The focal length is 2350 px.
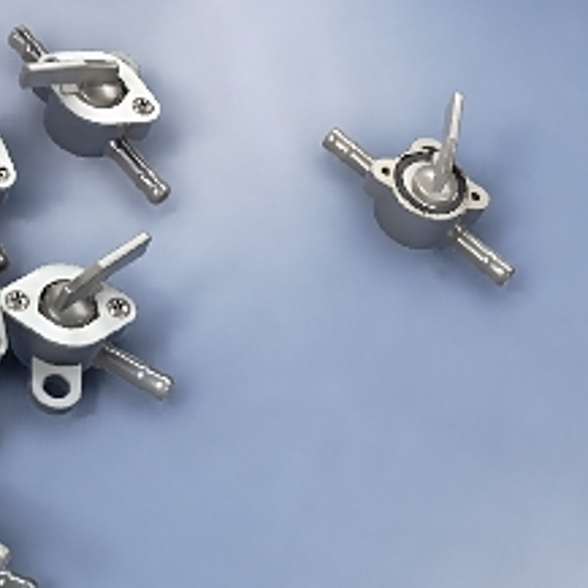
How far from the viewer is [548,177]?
0.597 meters

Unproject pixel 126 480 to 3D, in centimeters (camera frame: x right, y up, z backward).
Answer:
(-3.6, -4.0, -50.7)

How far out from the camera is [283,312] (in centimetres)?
54.6

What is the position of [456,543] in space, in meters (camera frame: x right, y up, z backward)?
(0.036, -0.056, -0.525)

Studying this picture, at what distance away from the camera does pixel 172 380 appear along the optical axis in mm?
517

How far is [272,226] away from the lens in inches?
22.04

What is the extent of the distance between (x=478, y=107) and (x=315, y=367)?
0.326 ft

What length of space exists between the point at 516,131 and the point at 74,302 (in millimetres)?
147

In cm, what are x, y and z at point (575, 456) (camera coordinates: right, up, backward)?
(6.5, -3.8, -54.9)

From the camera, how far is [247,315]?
543 millimetres

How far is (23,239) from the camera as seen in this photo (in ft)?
1.756

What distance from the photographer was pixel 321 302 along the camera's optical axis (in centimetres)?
55.1

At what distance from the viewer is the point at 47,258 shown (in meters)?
0.534

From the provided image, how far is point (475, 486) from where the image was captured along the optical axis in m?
0.535
